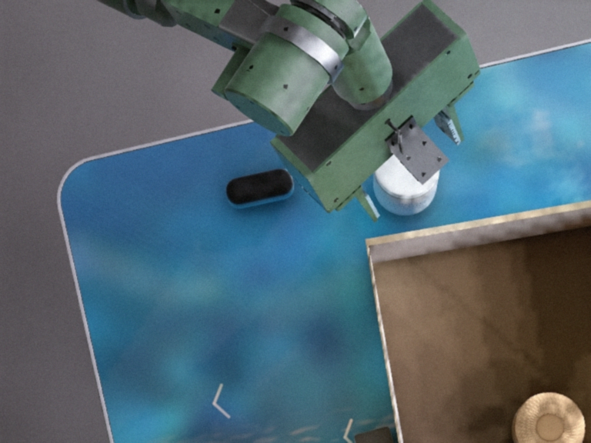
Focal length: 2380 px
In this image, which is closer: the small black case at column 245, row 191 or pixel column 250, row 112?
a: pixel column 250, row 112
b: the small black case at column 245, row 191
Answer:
a
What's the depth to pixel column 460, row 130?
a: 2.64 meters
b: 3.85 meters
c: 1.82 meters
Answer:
c
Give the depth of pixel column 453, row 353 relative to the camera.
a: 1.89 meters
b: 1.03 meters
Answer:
a
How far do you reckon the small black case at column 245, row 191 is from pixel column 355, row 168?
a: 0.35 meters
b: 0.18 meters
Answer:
b
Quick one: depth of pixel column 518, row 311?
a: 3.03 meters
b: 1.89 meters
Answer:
b
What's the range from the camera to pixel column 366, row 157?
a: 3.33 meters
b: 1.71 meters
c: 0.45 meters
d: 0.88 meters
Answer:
b
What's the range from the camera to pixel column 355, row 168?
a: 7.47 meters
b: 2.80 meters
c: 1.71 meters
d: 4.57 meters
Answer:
c
